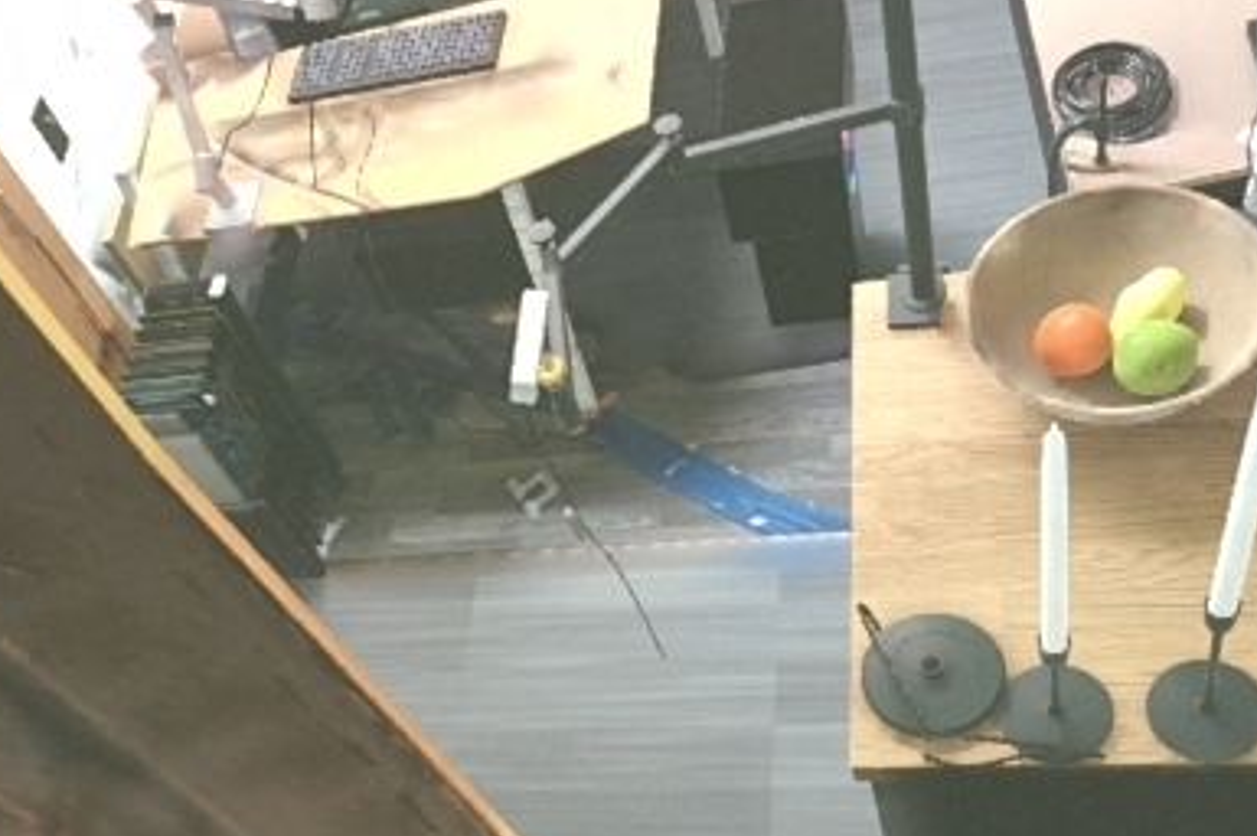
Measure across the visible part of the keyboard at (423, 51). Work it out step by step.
True size ≈ 37.9 cm
Edges: (294, 75), (502, 38)
Apparent size = sqrt((502 - 294)^2 + (75 - 38)^2) = 211 px
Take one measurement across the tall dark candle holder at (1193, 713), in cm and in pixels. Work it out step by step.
True size ≈ 9.5 cm
Edges: (1146, 698), (1243, 671)
Apparent size = sqrt((1243 - 1146)^2 + (698 - 671)^2) = 101 px
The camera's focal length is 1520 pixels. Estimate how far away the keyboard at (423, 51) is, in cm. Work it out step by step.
Distance from the camera = focal length * true size / apparent size = 1520 * 37.9 / 211 = 273.0 cm
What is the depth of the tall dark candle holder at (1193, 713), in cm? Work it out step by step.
Distance from the camera = focal length * true size / apparent size = 1520 * 9.5 / 101 = 143.0 cm
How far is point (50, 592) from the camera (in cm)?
142.0
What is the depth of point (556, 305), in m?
1.494
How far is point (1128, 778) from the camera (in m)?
1.506
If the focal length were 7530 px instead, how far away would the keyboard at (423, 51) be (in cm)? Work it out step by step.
Distance from the camera = focal length * true size / apparent size = 7530 * 37.9 / 211 = 1352.5 cm
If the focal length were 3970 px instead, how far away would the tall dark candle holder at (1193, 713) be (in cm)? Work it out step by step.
Distance from the camera = focal length * true size / apparent size = 3970 * 9.5 / 101 = 373.4 cm
